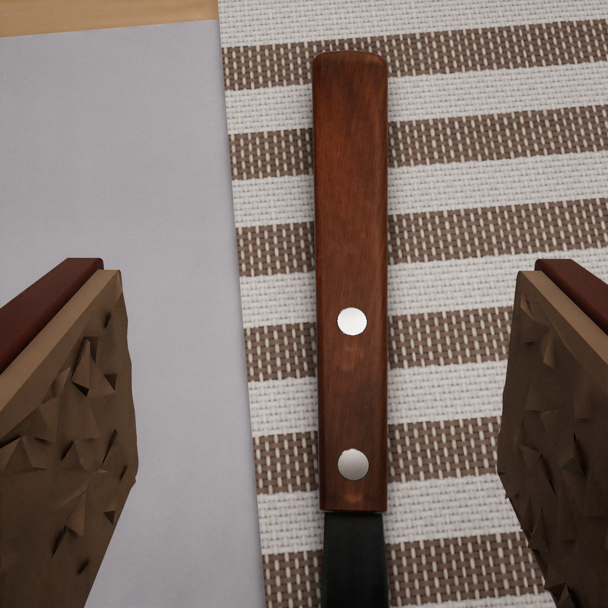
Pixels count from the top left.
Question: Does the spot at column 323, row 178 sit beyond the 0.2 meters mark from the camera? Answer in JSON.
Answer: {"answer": false}

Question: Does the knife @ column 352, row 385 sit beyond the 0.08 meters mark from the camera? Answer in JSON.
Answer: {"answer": true}

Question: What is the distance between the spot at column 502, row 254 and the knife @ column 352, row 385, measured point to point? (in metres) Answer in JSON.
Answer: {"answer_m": 0.047}

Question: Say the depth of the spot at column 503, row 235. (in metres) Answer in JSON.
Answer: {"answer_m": 0.159}

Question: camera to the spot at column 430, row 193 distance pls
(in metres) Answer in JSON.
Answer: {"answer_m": 0.162}

